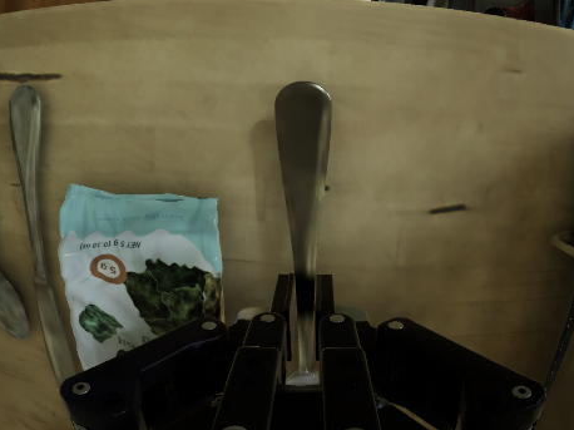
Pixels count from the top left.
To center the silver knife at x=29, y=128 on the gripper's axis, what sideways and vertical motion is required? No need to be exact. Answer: To line the gripper up with the silver knife at x=29, y=128 in its own frame, it should move 16 centimeters to the left and 7 centimeters up.
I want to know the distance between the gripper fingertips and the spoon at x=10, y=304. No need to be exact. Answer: Around 20 centimeters, I'd say.
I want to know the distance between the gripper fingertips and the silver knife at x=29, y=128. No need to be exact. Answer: Around 18 centimeters, I'd say.
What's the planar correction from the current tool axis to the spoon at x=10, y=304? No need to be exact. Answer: Move 19 centimeters to the left and 4 centimeters down.
